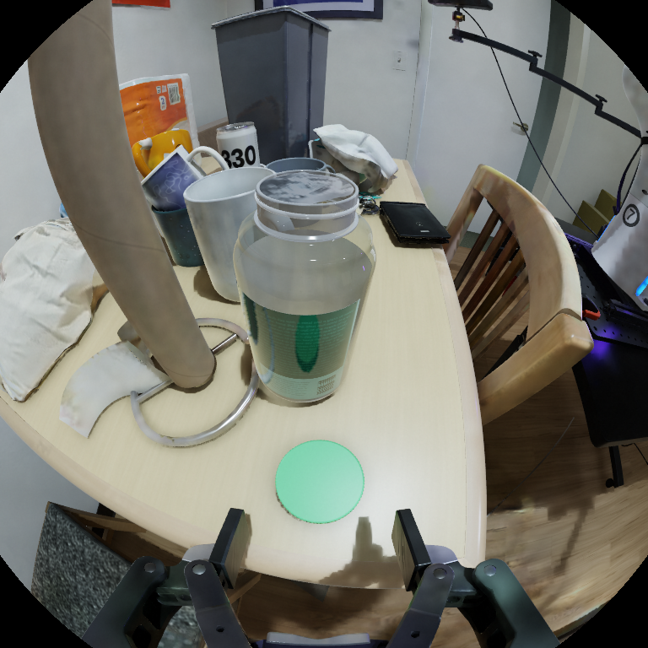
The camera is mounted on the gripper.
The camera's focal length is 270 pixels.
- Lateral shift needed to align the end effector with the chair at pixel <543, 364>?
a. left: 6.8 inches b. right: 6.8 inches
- b
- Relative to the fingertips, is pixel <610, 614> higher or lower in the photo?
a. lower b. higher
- a
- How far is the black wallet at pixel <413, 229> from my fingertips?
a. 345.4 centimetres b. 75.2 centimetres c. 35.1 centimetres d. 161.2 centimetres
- c
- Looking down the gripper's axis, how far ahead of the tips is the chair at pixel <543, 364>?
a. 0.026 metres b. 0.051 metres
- b
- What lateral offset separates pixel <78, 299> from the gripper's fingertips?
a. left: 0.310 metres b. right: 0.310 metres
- a
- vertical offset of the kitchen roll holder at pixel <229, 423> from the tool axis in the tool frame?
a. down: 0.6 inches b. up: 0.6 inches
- b
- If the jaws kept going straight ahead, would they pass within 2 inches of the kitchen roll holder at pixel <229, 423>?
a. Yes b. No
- b
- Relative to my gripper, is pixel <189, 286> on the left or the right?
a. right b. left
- b
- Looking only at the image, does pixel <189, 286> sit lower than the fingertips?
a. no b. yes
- a
